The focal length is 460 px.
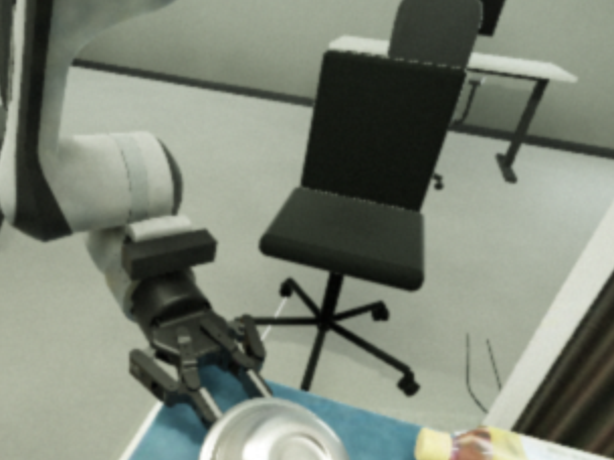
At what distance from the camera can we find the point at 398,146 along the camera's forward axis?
1562mm

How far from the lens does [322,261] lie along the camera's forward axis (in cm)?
128.4

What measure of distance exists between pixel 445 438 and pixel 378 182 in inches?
49.81

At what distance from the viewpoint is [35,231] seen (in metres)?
0.406

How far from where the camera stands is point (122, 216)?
458mm

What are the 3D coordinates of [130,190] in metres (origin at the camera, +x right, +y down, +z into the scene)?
(-0.180, -0.037, 0.449)

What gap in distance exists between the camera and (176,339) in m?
0.413

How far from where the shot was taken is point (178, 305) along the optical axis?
0.432m

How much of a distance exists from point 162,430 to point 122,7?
35.4 centimetres

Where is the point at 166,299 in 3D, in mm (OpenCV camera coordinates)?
(-139, 69, 427)

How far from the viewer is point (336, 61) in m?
1.498

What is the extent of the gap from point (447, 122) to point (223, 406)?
1274 millimetres

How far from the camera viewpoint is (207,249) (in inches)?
17.74

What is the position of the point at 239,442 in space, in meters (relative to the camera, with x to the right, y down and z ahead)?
(-0.052, 0.158, 0.319)

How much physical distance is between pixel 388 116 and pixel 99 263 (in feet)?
3.921

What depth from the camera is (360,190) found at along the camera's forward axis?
1641 mm

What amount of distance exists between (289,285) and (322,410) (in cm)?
139.1
